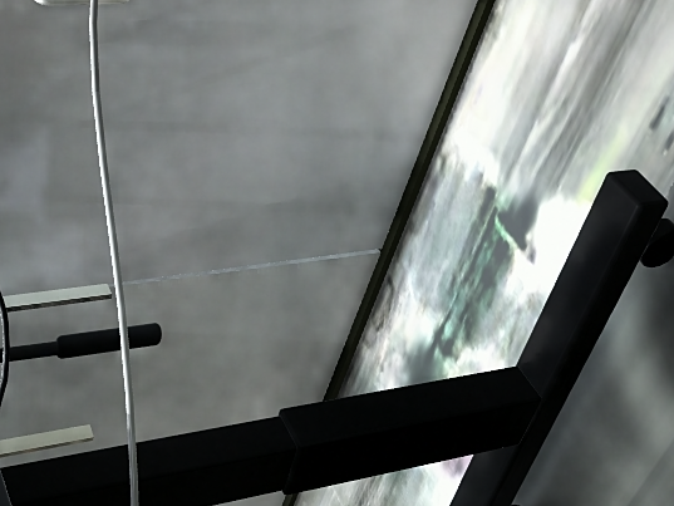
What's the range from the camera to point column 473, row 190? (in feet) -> 5.1
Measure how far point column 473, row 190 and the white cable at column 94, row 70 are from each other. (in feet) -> 2.7
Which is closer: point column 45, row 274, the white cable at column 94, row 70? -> white cable at column 94, row 70
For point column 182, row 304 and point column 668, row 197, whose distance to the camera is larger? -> point column 182, row 304
